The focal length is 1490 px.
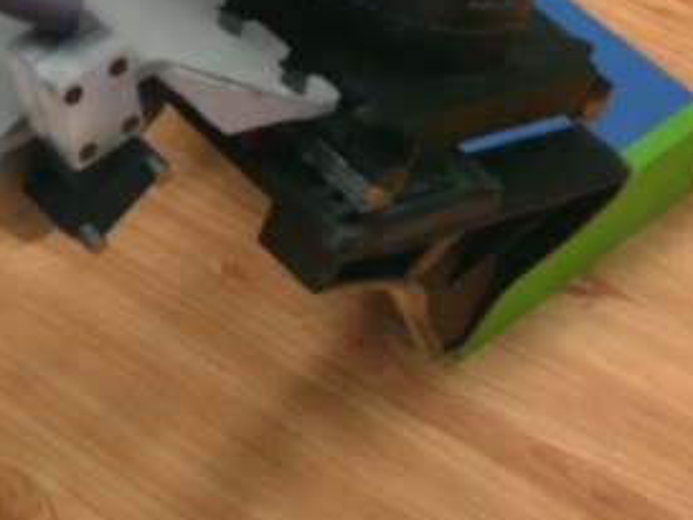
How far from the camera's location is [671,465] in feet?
1.40

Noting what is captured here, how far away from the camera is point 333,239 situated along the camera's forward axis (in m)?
0.29

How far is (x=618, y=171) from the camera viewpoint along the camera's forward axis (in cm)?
35.2

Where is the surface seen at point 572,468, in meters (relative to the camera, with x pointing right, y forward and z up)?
(0.066, 0.426, -0.060)

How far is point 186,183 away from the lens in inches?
19.38

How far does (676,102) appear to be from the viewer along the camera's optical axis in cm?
46.3

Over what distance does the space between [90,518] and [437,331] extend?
113 millimetres

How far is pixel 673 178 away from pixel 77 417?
199mm

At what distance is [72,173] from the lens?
0.860ft

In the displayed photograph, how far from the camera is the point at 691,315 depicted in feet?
1.50

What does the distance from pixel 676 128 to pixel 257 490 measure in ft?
0.56

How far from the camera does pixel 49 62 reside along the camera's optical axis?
23.9 centimetres

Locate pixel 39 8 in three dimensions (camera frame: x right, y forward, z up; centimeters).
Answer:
(-4.7, 23.5, 3.9)

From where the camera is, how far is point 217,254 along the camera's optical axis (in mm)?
474

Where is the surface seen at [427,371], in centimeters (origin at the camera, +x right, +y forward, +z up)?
(2.5, 44.7, -3.4)
